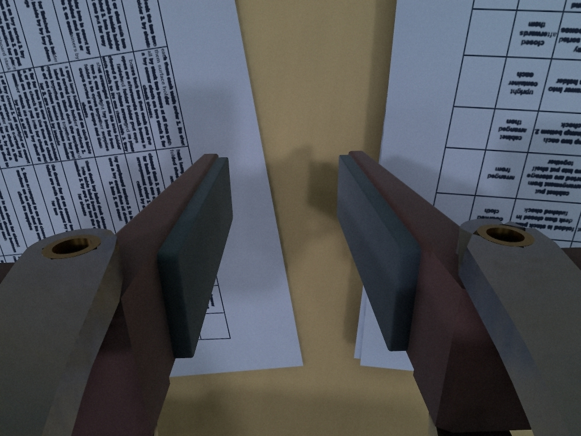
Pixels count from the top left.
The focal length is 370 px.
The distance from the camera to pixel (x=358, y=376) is 19.3 centimeters.
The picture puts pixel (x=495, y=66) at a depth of 13.3 centimeters.
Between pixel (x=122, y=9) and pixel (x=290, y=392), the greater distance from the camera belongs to pixel (x=290, y=392).
